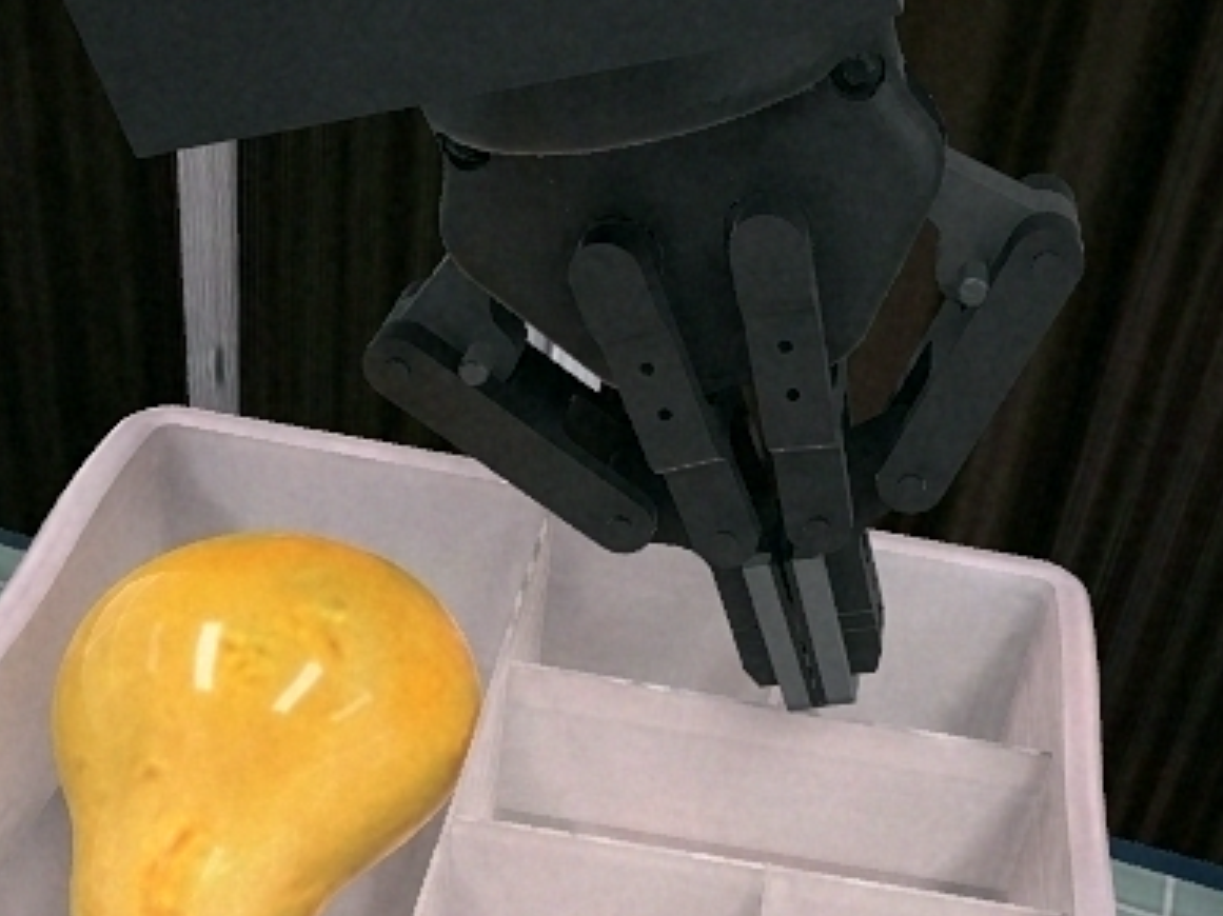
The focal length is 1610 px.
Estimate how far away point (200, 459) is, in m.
0.36
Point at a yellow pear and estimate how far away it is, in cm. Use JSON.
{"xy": [349, 728], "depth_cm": 28.6}
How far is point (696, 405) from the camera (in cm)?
27.1
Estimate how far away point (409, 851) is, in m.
0.34
